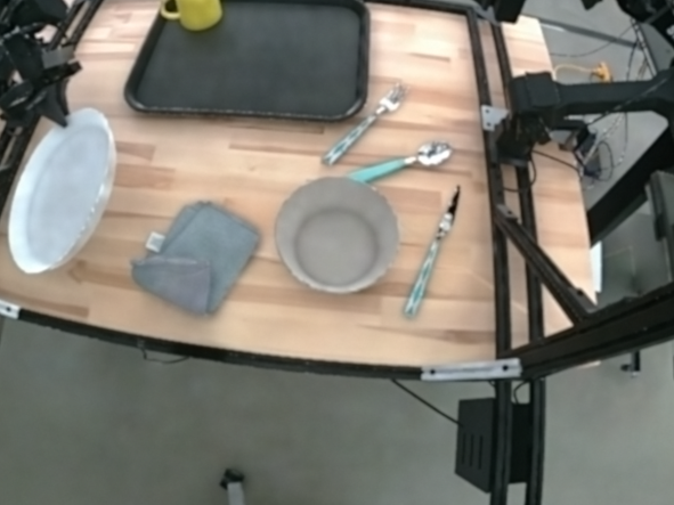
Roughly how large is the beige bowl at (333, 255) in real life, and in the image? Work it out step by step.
True size: about 16.9 cm
Edges: (274, 234), (400, 234)
Size in pixels = 400 - 274 = 126 px
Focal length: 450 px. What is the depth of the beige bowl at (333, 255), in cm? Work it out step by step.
Distance from the camera = focal length * true size / size in pixels = 450 * 16.9 / 126 = 60.4 cm
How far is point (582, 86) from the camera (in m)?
0.57
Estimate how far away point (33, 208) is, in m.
0.61
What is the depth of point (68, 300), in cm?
59.2
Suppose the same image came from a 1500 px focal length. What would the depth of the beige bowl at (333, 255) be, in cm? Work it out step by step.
Distance from the camera = focal length * true size / size in pixels = 1500 * 16.9 / 126 = 201.2 cm
